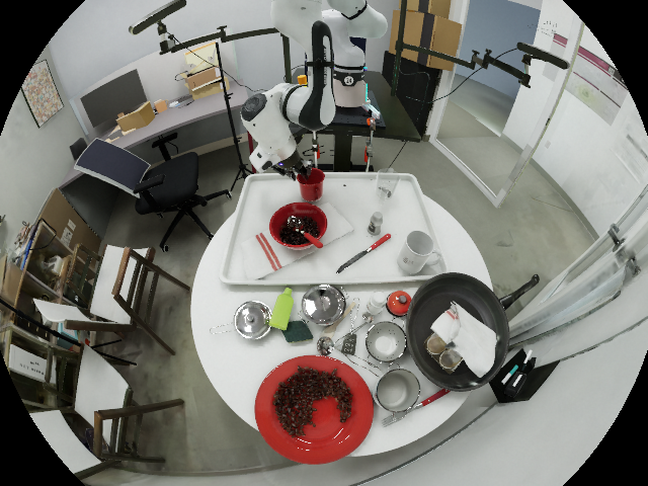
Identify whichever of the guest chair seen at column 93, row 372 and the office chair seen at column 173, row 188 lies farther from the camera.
The office chair
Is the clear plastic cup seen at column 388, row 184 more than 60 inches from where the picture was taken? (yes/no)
No
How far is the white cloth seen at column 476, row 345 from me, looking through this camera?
15.8 inches
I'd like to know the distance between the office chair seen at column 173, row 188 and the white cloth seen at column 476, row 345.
63.9 inches
